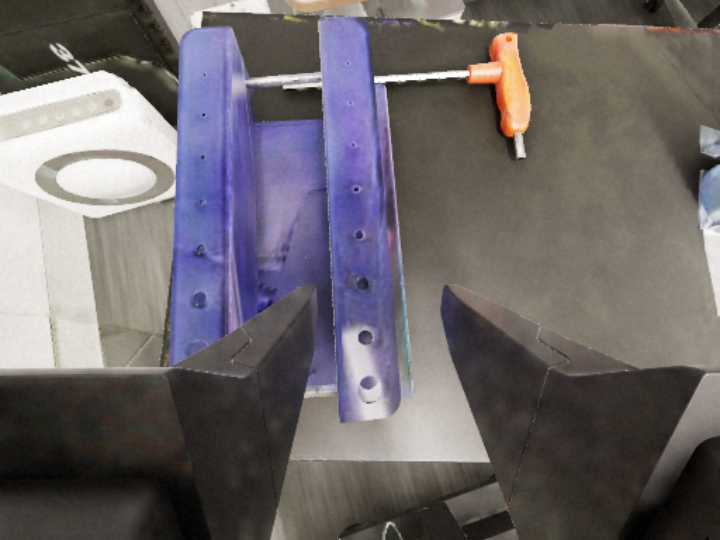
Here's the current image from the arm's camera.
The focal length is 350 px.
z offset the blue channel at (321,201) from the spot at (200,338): 95 mm
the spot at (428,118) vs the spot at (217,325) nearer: the spot at (217,325)
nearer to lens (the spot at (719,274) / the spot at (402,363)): the spot at (402,363)
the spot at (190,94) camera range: 168 mm
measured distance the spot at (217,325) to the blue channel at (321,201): 122 mm
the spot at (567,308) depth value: 235 mm
